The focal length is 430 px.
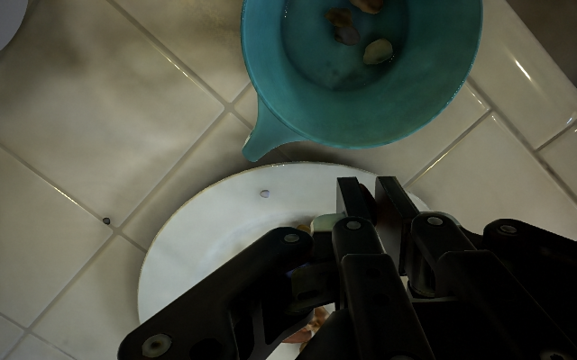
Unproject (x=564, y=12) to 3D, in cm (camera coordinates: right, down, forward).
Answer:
(69.8, -42.5, 109.8)

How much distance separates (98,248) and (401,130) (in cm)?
21.0

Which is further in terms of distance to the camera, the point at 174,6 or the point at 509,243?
the point at 174,6

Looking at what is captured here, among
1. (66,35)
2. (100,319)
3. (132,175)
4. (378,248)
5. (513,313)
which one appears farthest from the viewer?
(100,319)

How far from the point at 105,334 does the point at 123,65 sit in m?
0.193

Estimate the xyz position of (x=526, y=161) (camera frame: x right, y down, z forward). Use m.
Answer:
(0.144, -0.011, 0.263)

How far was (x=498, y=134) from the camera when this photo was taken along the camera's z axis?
257 millimetres

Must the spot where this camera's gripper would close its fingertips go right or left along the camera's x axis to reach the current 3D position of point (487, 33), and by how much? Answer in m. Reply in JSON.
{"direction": "right", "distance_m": 0.077}

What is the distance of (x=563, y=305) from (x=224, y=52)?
7.67 inches

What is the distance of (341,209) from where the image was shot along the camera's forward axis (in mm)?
155

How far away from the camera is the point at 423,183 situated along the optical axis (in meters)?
0.269

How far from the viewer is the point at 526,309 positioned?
8.3cm

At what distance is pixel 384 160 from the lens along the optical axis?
263 mm

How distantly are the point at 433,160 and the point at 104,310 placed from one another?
0.802 ft

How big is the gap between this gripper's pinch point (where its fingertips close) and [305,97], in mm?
73

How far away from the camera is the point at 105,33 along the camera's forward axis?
9.29 inches

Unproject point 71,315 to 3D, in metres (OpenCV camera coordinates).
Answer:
(-0.153, 0.096, 0.307)

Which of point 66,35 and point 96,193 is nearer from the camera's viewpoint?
point 66,35

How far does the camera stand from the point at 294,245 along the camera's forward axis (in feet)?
0.381

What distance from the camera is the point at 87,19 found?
0.233 metres

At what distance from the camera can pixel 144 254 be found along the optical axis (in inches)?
11.36

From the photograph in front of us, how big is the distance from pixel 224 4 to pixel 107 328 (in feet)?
0.771

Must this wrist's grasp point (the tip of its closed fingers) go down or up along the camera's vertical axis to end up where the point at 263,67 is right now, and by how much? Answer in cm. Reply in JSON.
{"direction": "up", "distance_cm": 5.9}

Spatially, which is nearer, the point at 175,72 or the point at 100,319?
the point at 175,72

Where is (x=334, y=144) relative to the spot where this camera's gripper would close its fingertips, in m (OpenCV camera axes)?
(-0.009, -0.024, 0.022)

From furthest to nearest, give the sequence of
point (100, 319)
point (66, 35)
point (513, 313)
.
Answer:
point (100, 319)
point (66, 35)
point (513, 313)
